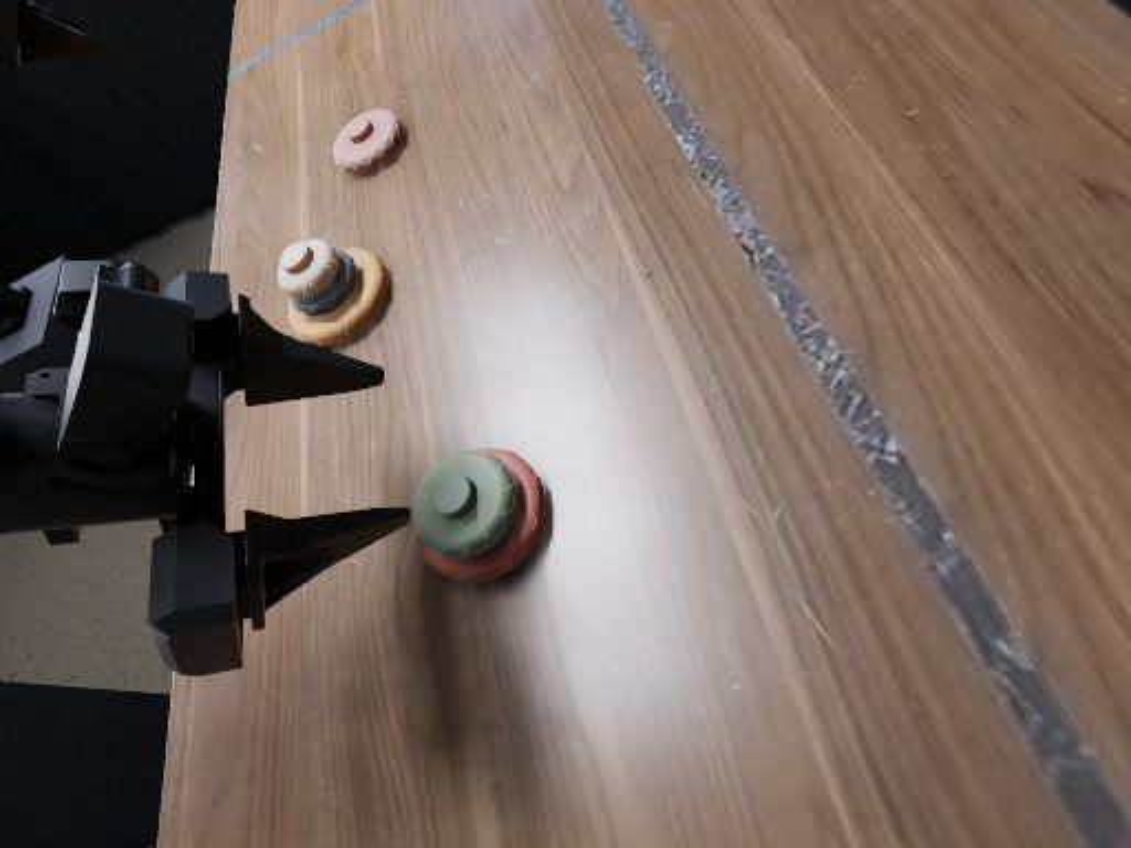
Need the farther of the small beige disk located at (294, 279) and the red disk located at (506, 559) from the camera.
the small beige disk

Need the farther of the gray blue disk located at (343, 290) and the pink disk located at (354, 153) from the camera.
the pink disk

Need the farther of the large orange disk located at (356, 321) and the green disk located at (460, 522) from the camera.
the large orange disk

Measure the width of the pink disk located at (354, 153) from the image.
2.9 in

